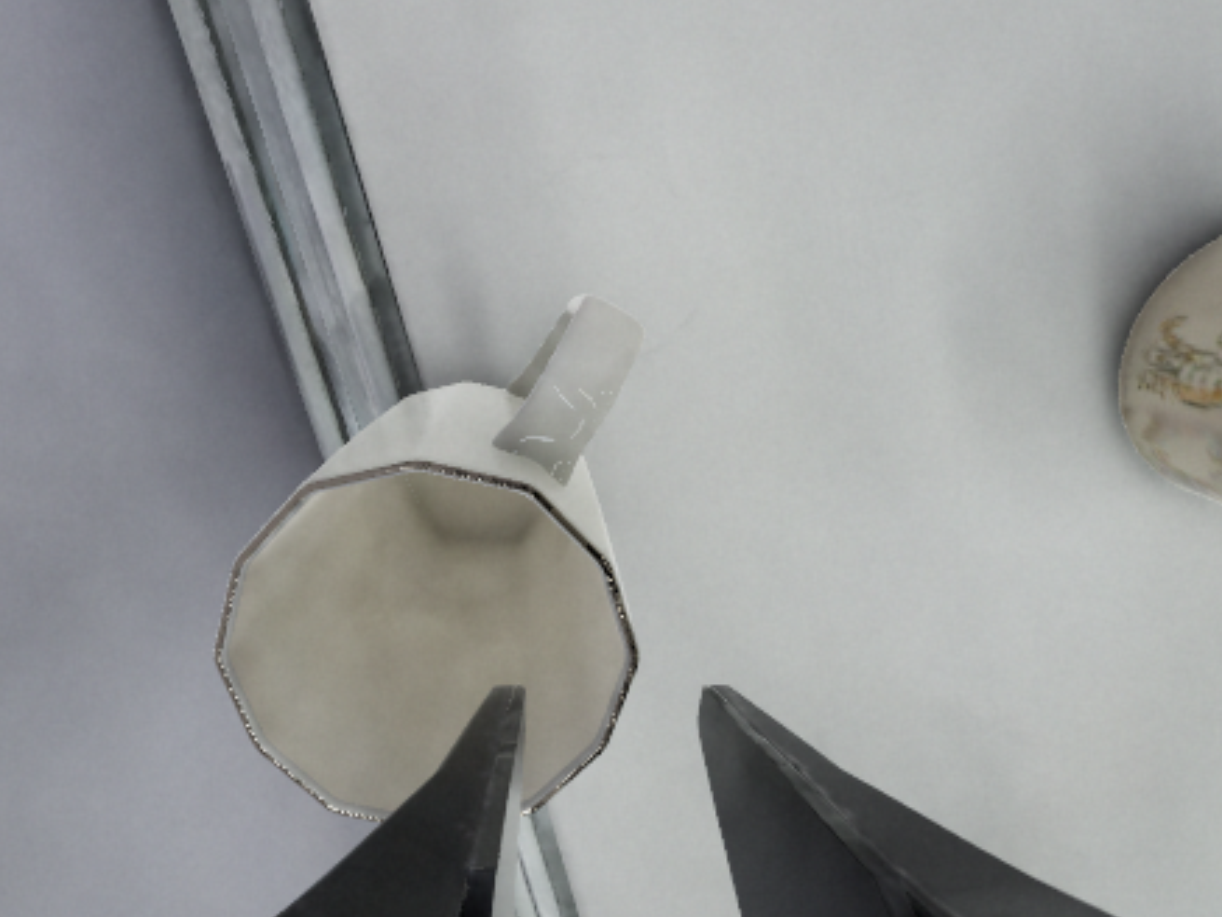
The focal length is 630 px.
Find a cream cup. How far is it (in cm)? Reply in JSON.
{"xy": [348, 686], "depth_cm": 15.7}
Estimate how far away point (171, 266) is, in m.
0.219
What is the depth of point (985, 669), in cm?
25.3
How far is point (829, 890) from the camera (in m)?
0.067
